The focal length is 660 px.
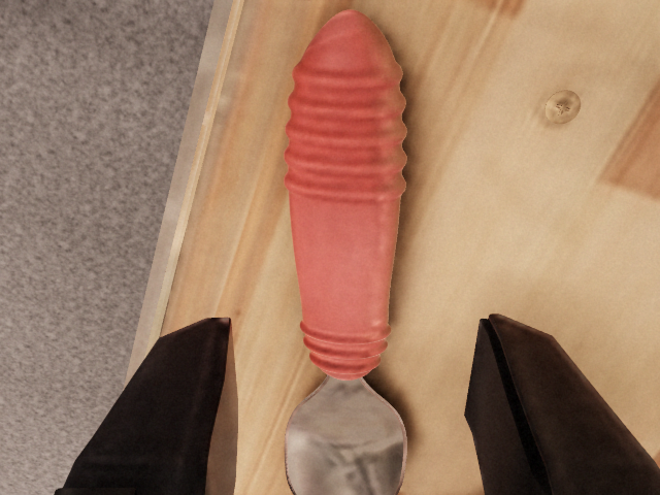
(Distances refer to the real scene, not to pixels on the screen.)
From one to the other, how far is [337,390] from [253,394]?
0.080ft

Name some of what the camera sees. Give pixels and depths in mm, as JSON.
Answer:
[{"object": "spoon", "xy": [359, 108], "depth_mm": 120}]

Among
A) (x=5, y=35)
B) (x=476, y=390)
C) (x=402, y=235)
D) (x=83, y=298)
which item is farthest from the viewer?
(x=83, y=298)

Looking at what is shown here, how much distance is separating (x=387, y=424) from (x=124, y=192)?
0.706 metres

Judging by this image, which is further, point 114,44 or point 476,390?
point 114,44

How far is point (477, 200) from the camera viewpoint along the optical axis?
14.5 cm

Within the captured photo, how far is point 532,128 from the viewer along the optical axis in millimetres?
136

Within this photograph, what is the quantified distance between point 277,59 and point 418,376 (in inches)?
3.51

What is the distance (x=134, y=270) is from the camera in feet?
2.893

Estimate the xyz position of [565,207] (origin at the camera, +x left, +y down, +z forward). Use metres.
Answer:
(-0.052, -0.009, 0.146)

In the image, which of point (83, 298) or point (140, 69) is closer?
point (140, 69)

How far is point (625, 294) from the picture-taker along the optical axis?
0.158m

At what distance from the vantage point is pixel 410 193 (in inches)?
5.69

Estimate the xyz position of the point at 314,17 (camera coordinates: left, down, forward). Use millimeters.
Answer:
(3, -44, 125)

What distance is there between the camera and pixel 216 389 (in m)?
0.096

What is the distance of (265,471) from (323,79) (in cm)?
12.2

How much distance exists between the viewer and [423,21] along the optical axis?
0.411 ft

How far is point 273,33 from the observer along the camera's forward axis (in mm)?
127
